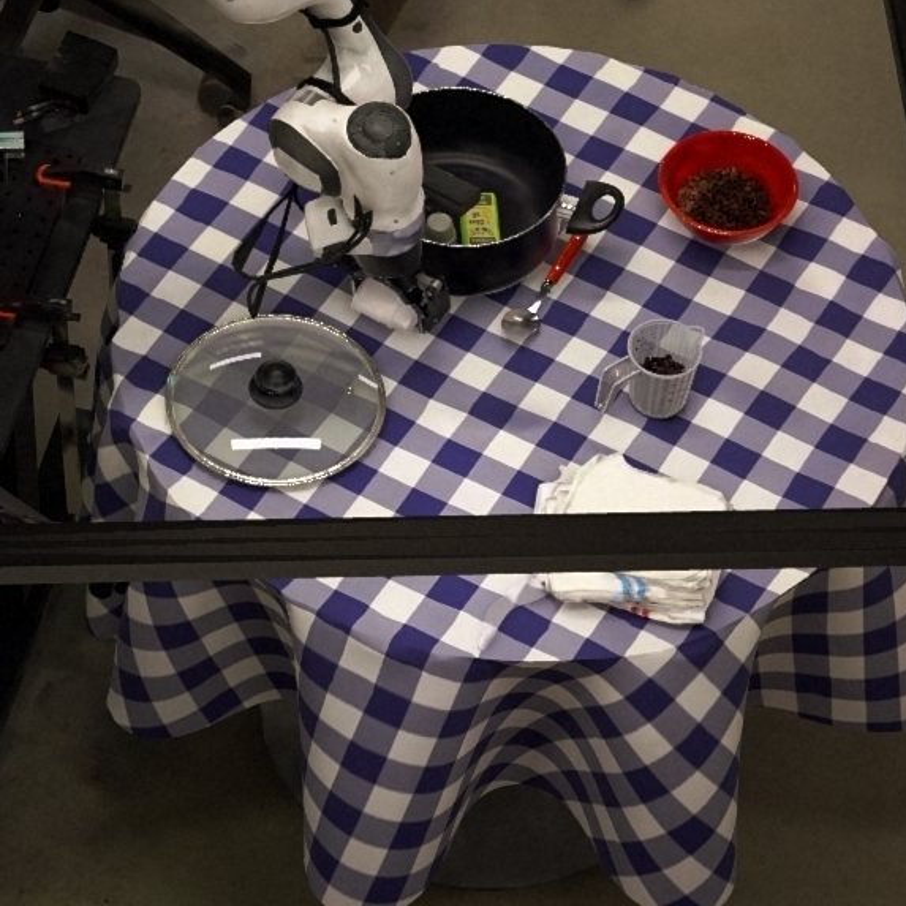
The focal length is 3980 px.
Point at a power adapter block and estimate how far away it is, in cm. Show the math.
Location: (89, 78)
Endpoints: (50, 58), (104, 88)
Size in the image = √((104 - 50)² + (88 - 58)²) = 62 px
Real size ≈ 7.2 cm
Distance from the camera = focal length × real size / size in the image = 3980 × 7.2 / 62 = 462.2 cm
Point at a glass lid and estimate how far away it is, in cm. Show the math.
Location: (280, 400)
Endpoints: (164, 400), (385, 400)
Size in the image = 385 - 164 = 221 px
Real size ≈ 24.4 cm
Distance from the camera = focal length × real size / size in the image = 3980 × 24.4 / 221 = 439.4 cm
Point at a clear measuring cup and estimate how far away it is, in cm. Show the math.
Location: (687, 348)
Endpoints: (641, 413), (660, 319)
Size in the image = √((660 - 641)² + (413 - 319)²) = 96 px
Real size ≈ 10.8 cm
Distance from the camera = focal length × real size / size in the image = 3980 × 10.8 / 96 = 447.8 cm
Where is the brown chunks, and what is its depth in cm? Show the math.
Location: (751, 207)
Endpoints: (678, 204), (769, 194)
Size in the image = √((769 - 678)² + (204 - 194)²) = 92 px
Real size ≈ 11.0 cm
Distance from the camera = focal length × real size / size in the image = 3980 × 11.0 / 92 = 475.9 cm
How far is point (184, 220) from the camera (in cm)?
457.6
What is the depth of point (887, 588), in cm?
444.7
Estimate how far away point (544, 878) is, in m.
4.90
